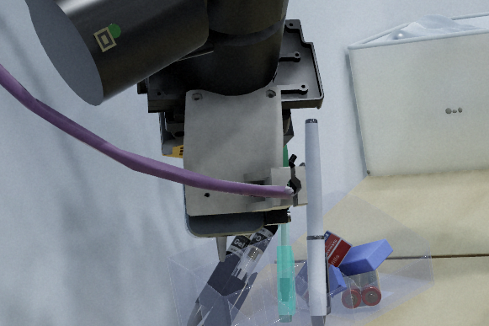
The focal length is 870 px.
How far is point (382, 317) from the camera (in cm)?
59.6
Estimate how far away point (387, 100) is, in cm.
98.7
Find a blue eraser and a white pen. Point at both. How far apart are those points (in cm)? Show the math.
Blue eraser: at (364, 256), depth ≈ 61.3 cm
White pen: at (315, 221), depth ≈ 58.5 cm
Difference across the image ≈ 4.4 cm
Depth difference = 61.3 - 58.5 = 2.8 cm
Distance = sqrt(difference across the image^2 + depth difference^2) = sqrt(4.4^2 + 2.8^2) = 5.2 cm
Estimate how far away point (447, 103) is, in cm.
96.4
